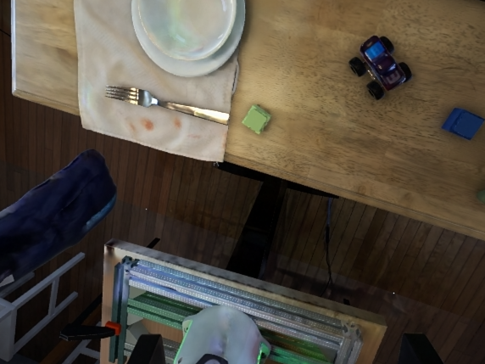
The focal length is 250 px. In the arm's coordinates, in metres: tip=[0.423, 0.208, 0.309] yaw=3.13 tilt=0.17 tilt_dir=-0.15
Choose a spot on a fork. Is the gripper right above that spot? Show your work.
Fork: pixel (145, 95)
Going straight down, the gripper lands at: (299, 147)
Offset right in the picture: about -0.253 m
Offset up in the picture: about 0.080 m
Picture right, in the arm's axes = (cos(yaw), sin(yaw)) = (cos(3.13), sin(3.13)) = (-1.000, 0.012)
Picture up, in the arm's axes = (-sin(yaw), cos(yaw)) = (-0.012, -1.000)
Move = offset right * picture right + offset up * picture up = -0.253 * (-1.000, 0.012) + 0.080 * (-0.012, -1.000) = (0.252, -0.083) m
Target = tip + move = (0.423, 0.208) + (0.252, -0.083) = (0.675, 0.125) m
Length of the move = sqrt(0.252^2 + (-0.083)^2) = 0.265 m
Lined up (within 0.02 m)? 0.265 >= 0.02, so no
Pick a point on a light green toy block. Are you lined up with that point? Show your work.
Light green toy block: pixel (251, 121)
Going straight down, the gripper lands at: (299, 147)
Offset right in the picture: about -0.073 m
Offset up in the picture: about 0.043 m
Picture right, in the arm's axes = (cos(yaw), sin(yaw)) = (cos(3.13), sin(3.13)) = (-1.000, 0.012)
Picture up, in the arm's axes = (-sin(yaw), cos(yaw)) = (-0.012, -1.000)
Move = offset right * picture right + offset up * picture up = -0.073 * (-1.000, 0.012) + 0.043 * (-0.012, -1.000) = (0.072, -0.044) m
Target = tip + move = (0.423, 0.208) + (0.072, -0.044) = (0.495, 0.164) m
Length of the move = sqrt(0.072^2 + (-0.044)^2) = 0.084 m
Lined up (within 0.02 m)? 0.084 >= 0.02, so no
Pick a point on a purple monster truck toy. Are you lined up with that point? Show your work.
Purple monster truck toy: pixel (392, 74)
Going straight down, the gripper lands at: (299, 147)
Offset right in the picture: about 0.111 m
Offset up in the picture: about 0.108 m
Picture right, in the arm's axes = (cos(yaw), sin(yaw)) = (cos(3.13), sin(3.13)) = (-1.000, 0.012)
Picture up, in the arm's axes = (-sin(yaw), cos(yaw)) = (-0.012, -1.000)
Move = offset right * picture right + offset up * picture up = 0.111 * (-1.000, 0.012) + 0.108 * (-0.012, -1.000) = (-0.112, -0.107) m
Target = tip + move = (0.423, 0.208) + (-0.112, -0.107) = (0.311, 0.101) m
Length of the move = sqrt((-0.112)^2 + (-0.107)^2) = 0.155 m
Lined up (within 0.02 m)? 0.155 >= 0.02, so no
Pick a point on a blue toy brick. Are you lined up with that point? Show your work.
Blue toy brick: pixel (462, 125)
Going straight down, the gripper lands at: (299, 147)
Offset right in the picture: about 0.209 m
Offset up in the picture: about 0.043 m
Picture right, in the arm's axes = (cos(yaw), sin(yaw)) = (cos(3.13), sin(3.13)) = (-1.000, 0.012)
Picture up, in the arm's axes = (-sin(yaw), cos(yaw)) = (-0.012, -1.000)
Move = offset right * picture right + offset up * picture up = 0.209 * (-1.000, 0.012) + 0.043 * (-0.012, -1.000) = (-0.210, -0.040) m
Target = tip + move = (0.423, 0.208) + (-0.210, -0.040) = (0.213, 0.168) m
Length of the move = sqrt((-0.210)^2 + (-0.040)^2) = 0.214 m
Lined up (within 0.02 m)? 0.214 >= 0.02, so no
